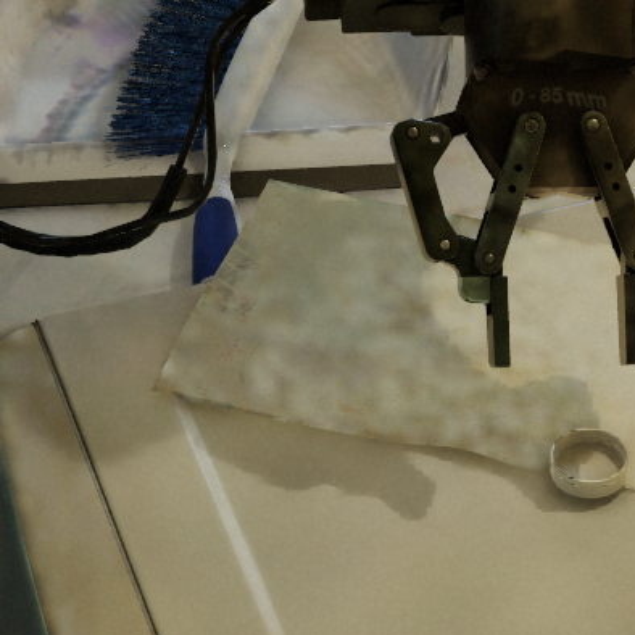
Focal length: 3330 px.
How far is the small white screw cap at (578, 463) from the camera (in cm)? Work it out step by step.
Real size ≈ 3.4 cm
Endpoints: (551, 463), (628, 463)
Size in the image = 628 - 551 = 77 px
Distance from the camera = focal length * real size / size in the image = 3330 * 3.4 / 77 = 147.0 cm
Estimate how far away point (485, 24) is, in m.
1.36
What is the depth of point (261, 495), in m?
1.41
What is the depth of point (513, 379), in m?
1.46
